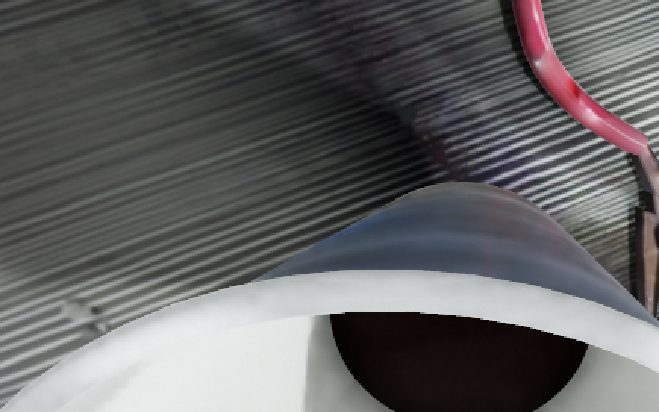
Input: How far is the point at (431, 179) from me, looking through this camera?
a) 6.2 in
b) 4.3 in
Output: a)
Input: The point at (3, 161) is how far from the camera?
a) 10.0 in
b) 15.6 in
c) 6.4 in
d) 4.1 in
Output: c)
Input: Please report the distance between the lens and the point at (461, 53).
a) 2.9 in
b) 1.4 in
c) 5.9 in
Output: c)
